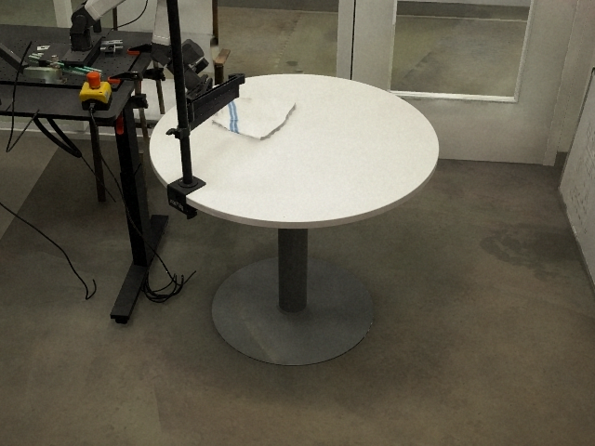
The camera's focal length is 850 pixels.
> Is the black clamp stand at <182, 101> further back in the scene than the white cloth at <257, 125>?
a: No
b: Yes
a
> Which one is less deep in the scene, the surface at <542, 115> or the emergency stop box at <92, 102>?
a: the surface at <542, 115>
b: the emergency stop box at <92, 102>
b
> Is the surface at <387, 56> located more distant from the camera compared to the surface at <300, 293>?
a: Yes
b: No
a
